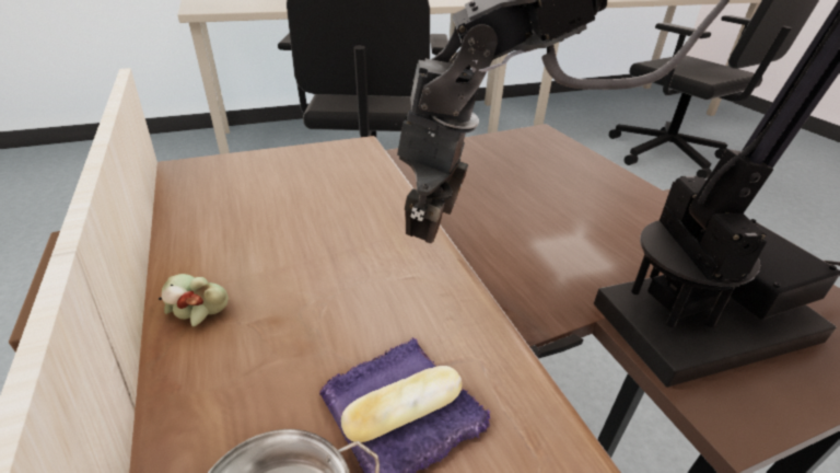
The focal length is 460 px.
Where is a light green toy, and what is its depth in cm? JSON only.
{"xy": [189, 302], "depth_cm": 44.2}
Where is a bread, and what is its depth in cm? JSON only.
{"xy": [405, 396], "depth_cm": 35.6}
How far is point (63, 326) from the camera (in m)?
0.283
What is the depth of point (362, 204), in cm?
65.5
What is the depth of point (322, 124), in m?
1.668
